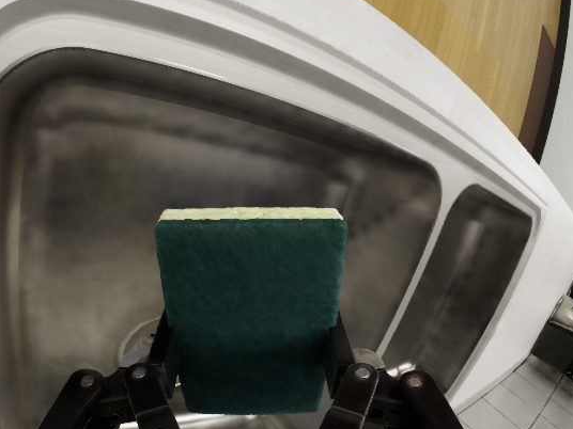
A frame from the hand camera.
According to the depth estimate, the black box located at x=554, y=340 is 112 cm from the camera.
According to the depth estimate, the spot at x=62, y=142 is 23 cm from the camera.
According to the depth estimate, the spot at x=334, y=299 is 14 cm from the camera.
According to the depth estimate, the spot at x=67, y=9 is 12 cm from the camera.
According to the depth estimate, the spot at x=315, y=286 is 13 cm from the camera.
